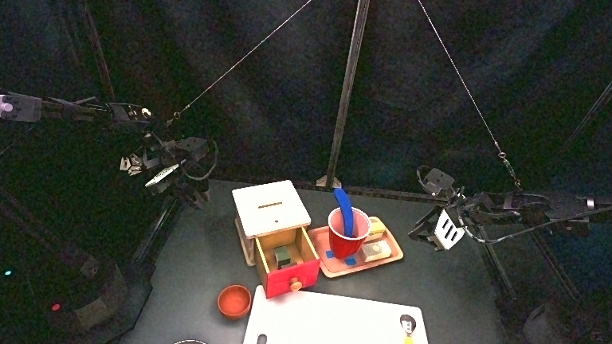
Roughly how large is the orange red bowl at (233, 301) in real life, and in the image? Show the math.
Real size ≈ 6.9 cm
Opposite edges: (234, 285), (234, 319)
Size in the image = 319 - 285 = 34 px
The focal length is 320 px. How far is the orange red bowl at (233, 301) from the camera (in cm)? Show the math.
Depth = focal length × real size / size in the image = 320 × 6.9 / 34 = 64.9 cm
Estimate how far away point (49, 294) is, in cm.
54.7
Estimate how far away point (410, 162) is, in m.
0.917
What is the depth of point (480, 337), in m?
0.666
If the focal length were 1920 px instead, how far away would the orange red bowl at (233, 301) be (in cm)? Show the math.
Depth = focal length × real size / size in the image = 1920 × 6.9 / 34 = 389.6 cm
